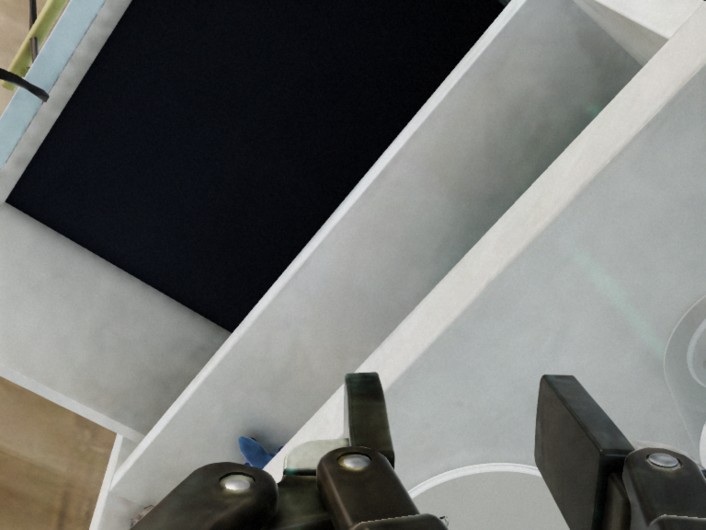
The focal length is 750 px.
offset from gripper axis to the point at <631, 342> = 10.7 cm right; 4.6 cm down
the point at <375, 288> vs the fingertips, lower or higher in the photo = higher
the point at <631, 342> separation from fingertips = 19.6 cm
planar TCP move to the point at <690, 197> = 11.8 cm right; 2.3 cm up
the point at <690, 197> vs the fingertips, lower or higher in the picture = higher
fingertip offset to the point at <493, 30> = 7.9 cm right; 9.4 cm up; 34.1 cm forward
